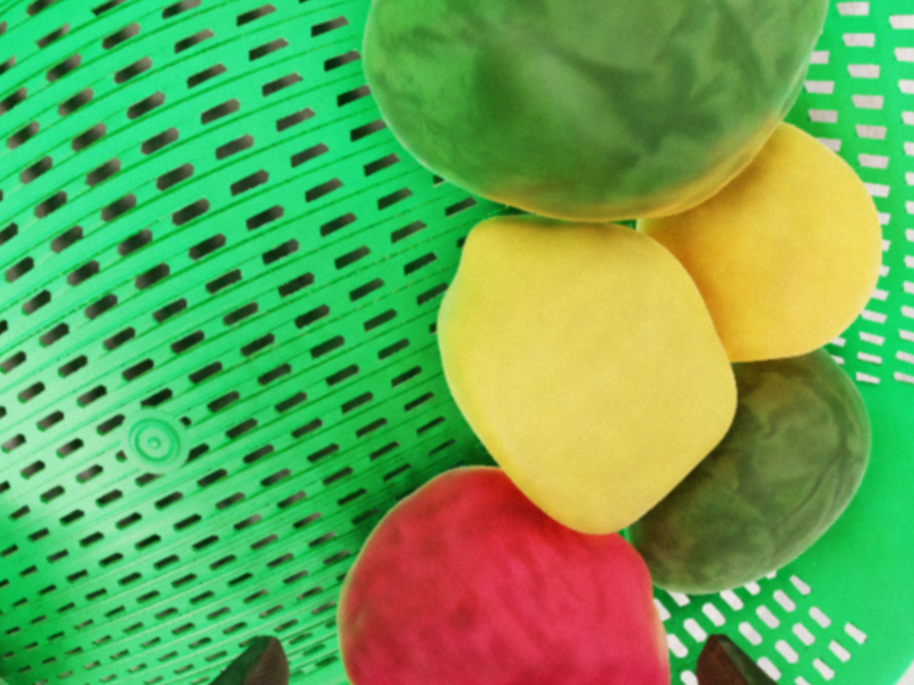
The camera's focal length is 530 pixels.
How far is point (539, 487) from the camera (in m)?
0.081
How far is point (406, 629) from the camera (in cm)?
8.0
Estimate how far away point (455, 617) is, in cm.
8.0
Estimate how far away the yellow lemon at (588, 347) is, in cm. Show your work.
Real size ≈ 4.2 cm
Edges: (475, 433), (687, 273)
Size in the image = √((687 − 475)² + (433 − 273)²) = 266 px
Depth = focal length × real size ÷ size in the image = 530 × 4.2 ÷ 266 = 8.4 cm
